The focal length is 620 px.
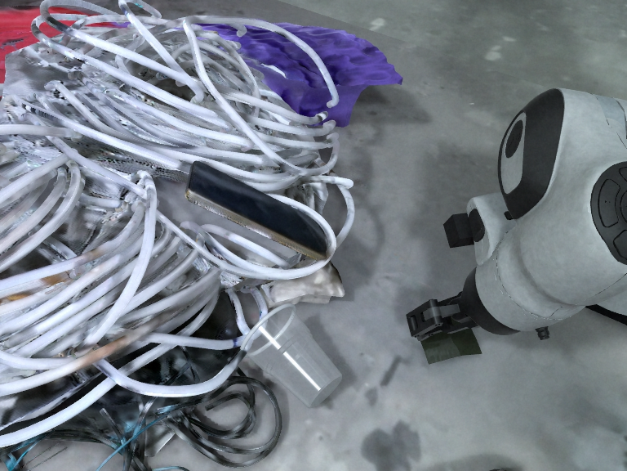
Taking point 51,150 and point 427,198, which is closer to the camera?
point 51,150

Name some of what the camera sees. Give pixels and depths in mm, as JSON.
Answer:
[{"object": "clear plastic cup", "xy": [281, 358], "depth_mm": 652}, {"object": "phone", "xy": [298, 229], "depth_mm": 688}]

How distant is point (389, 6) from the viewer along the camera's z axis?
140.5 centimetres

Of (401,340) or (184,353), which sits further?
(401,340)

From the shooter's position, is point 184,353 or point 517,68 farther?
point 517,68

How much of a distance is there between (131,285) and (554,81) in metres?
0.975

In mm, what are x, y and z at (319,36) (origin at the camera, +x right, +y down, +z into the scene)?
(9, -297, 930)

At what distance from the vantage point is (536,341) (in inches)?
29.81

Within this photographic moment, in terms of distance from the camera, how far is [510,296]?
1.701 feet

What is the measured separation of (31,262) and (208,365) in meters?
0.217

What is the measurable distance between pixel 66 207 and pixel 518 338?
54.0cm

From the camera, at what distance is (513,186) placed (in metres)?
0.499

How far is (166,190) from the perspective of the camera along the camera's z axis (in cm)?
72.4

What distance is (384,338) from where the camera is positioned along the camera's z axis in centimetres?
74.6

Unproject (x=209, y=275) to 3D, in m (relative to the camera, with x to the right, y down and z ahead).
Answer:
(-0.114, 0.044, 0.685)

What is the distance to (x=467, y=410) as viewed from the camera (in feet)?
2.241

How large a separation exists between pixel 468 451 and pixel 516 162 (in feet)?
1.052

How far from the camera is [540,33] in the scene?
4.449 ft
